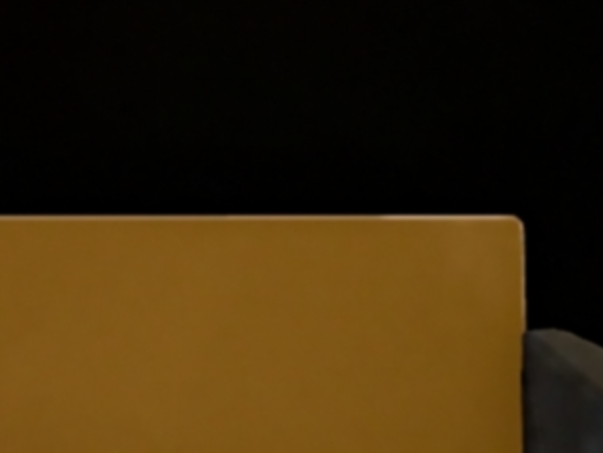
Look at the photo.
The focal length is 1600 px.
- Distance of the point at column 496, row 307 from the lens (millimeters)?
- That's 102 mm.
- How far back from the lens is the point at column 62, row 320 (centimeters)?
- 9.9 cm or so.
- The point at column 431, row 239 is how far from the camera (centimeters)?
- Maybe 10.2 cm.
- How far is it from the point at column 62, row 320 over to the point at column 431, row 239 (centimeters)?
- That's roughly 2.4 cm.
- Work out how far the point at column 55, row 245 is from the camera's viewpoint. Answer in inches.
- Maybe 3.9 in.
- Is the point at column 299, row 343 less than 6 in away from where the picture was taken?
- Yes.
